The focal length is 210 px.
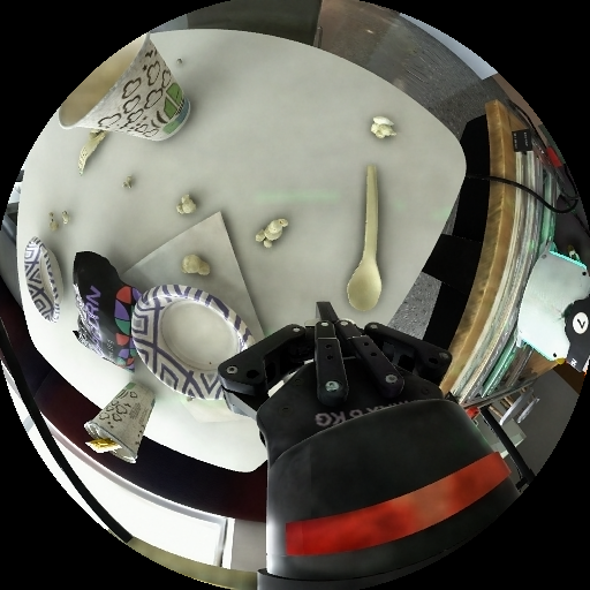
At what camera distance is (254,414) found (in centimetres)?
7.7

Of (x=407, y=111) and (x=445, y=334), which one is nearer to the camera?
(x=407, y=111)

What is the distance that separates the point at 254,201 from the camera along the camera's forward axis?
6.94 inches

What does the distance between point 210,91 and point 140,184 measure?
12.5cm

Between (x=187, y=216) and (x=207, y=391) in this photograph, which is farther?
(x=207, y=391)

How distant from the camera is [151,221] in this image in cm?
17.6

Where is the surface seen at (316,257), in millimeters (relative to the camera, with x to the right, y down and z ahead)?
(21, -36, 198)

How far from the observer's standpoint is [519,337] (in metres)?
0.192

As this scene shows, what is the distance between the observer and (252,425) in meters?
0.292

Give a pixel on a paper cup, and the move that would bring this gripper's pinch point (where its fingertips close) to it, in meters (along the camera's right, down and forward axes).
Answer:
(164, 104), offset (-0.128, -0.168, -0.083)

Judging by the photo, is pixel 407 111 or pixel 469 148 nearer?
pixel 407 111

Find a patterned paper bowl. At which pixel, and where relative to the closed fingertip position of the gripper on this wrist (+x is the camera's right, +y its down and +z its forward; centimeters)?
(168, 320), offset (-17.3, 1.6, 4.1)

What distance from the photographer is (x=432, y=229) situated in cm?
18.9

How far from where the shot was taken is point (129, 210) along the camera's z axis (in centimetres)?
16.8

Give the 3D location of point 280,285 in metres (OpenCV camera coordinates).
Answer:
(-0.014, -0.010, 0.207)

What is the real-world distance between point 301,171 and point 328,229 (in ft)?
0.203

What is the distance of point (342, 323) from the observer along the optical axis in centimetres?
12.8

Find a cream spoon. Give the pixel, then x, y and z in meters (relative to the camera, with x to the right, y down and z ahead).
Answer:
[368, 286], at (0.076, -0.009, 0.208)

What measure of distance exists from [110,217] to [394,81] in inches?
52.88

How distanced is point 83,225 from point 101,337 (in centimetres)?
15.4

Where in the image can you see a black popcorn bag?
(93,299)
